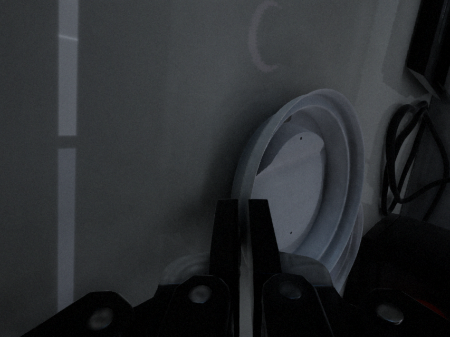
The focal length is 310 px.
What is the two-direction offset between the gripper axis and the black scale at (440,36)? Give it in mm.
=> right 180 mm, up 58 mm
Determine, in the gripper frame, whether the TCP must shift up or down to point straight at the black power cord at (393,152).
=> down
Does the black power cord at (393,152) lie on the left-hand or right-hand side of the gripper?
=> right
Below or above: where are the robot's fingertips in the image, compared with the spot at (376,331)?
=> above
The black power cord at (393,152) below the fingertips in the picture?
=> no
